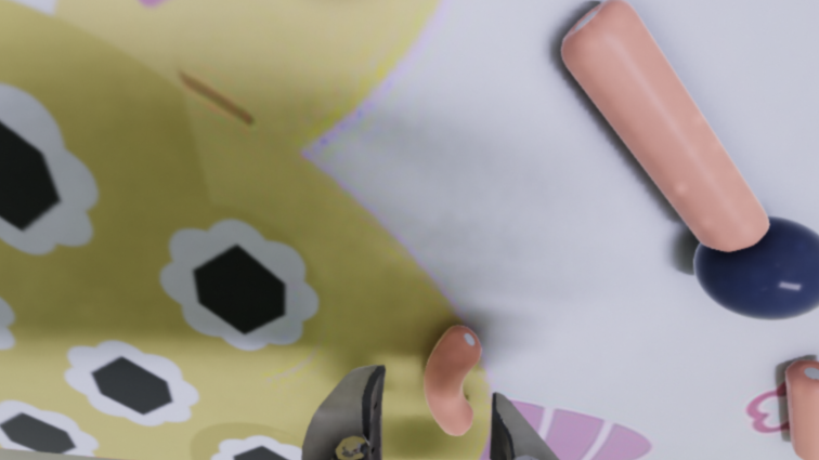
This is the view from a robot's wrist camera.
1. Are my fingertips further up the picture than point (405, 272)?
no
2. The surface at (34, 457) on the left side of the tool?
yes
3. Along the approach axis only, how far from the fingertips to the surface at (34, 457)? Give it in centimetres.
7.0 cm
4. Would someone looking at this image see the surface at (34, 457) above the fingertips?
no
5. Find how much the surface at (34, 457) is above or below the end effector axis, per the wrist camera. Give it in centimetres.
down 10.4 cm
